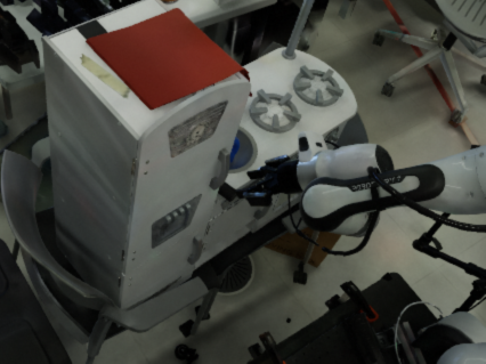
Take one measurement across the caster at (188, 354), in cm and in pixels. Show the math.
Real size ~ 8.1 cm
Opposite edges: (175, 348), (197, 359)
Size in pixels = sqrt((197 - 175)**2 + (359 - 348)**2) = 25 px
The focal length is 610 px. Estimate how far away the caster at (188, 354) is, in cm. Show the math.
Depth = focal length * real size / size in pixels = 610 * 8.1 / 25 = 197.6 cm
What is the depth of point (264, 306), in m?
2.248
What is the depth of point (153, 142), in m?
1.011
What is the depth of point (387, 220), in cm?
256.4
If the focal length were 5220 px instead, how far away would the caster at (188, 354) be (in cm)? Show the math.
Depth = focal length * real size / size in pixels = 5220 * 8.1 / 25 = 1691.3 cm
